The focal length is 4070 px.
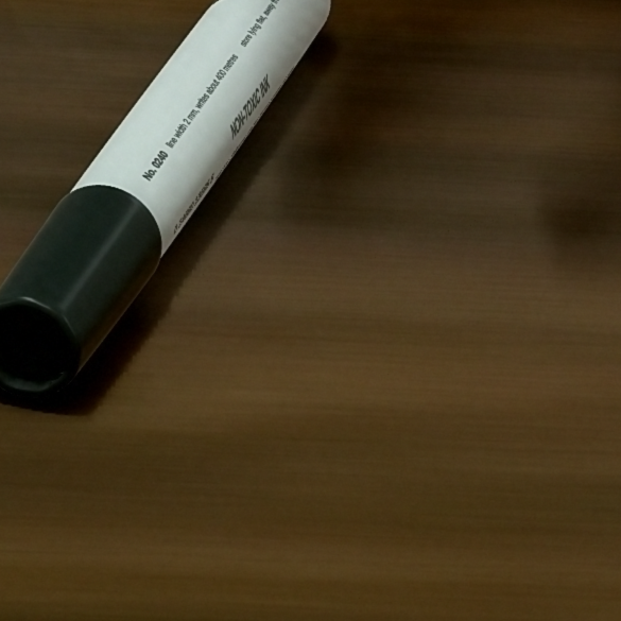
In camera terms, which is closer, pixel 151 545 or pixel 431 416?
pixel 151 545

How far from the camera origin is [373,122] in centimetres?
64.8

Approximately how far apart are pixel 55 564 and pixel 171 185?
88 millimetres

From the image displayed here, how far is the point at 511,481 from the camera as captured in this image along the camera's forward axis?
0.547m

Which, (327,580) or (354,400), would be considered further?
(354,400)

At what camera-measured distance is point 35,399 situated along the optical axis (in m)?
0.554

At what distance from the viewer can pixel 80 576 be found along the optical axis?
51.3 cm

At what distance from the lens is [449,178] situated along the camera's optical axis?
2.074 feet

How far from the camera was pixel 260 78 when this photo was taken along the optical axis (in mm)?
628

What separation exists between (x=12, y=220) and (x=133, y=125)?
2.3 centimetres

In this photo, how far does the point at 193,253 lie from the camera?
1.967ft

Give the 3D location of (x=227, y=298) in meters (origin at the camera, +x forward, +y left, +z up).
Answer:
(0.587, 0.012, 0.002)

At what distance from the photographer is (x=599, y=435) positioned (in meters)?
0.561

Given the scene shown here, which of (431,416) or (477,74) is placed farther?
(477,74)

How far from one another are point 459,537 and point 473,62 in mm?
160

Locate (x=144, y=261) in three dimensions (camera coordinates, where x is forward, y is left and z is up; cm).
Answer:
(57.1, 2.3, 0.7)

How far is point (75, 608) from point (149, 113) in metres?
0.116
